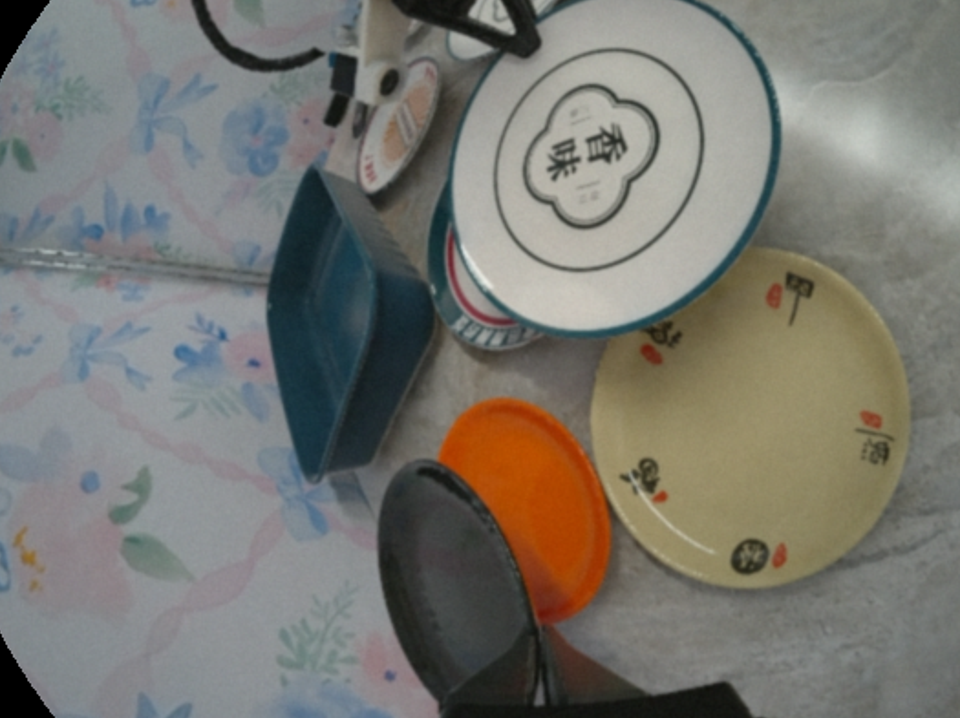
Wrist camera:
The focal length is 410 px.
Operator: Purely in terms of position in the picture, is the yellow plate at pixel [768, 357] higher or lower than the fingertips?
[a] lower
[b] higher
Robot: [b]
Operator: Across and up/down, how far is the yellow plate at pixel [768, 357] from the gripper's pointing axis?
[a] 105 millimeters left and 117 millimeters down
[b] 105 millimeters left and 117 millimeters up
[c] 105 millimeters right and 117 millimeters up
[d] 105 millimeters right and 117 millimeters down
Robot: [c]
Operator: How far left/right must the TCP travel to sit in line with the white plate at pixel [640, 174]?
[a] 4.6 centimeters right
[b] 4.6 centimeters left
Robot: [a]
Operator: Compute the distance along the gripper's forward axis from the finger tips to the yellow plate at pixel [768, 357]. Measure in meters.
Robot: 0.015 meters.
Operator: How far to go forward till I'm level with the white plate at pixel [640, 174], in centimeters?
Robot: 1.0 centimeters.
